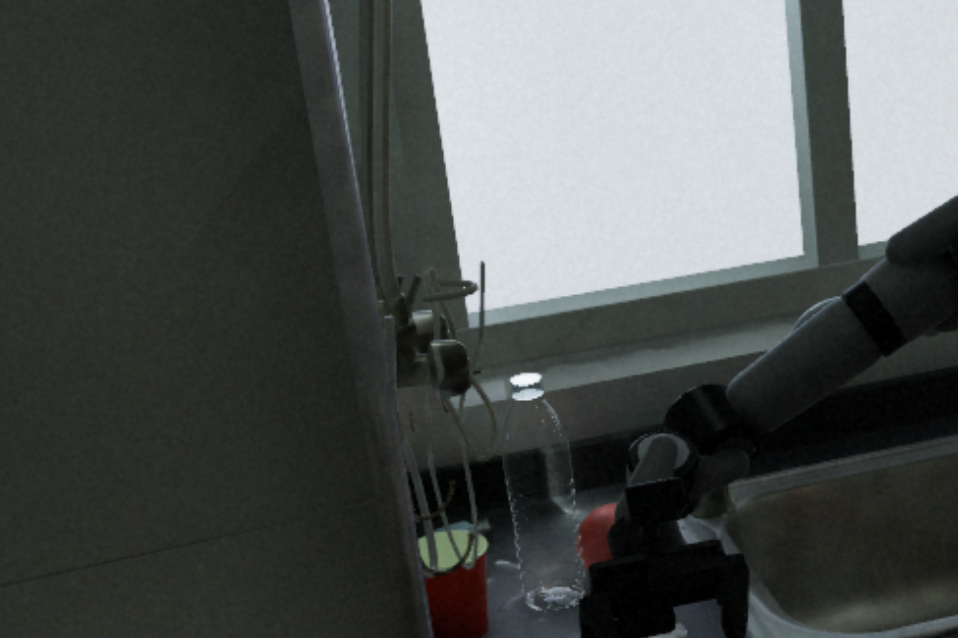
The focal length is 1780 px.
| the clear plastic bottle at (540, 544) estimated length | 0.2 m |
| the clear plastic bottle at (540, 544) depth from viewpoint | 1.6 m |
